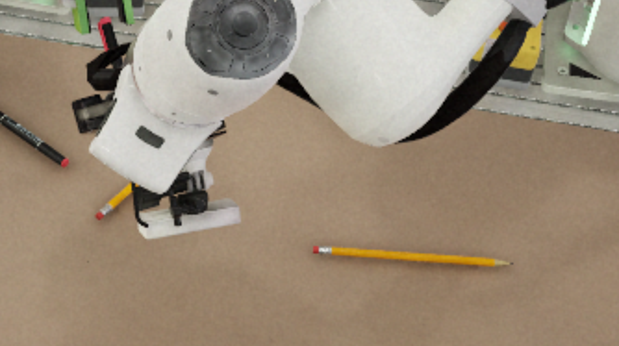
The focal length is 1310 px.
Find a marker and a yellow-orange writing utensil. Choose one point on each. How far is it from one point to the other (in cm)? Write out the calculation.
Marker: pixel (17, 128), depth ≈ 127.3 cm
Yellow-orange writing utensil: pixel (373, 254), depth ≈ 119.2 cm
Difference in the image plane ≈ 35.5 cm
Depth difference = 127.3 - 119.2 = 8.1 cm
Distance = √(difference in the image plane² + depth difference²) = √(35.5² + 8.1²) = 36.4 cm
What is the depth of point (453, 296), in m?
1.171
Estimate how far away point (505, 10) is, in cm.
90.5
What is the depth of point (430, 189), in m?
1.259
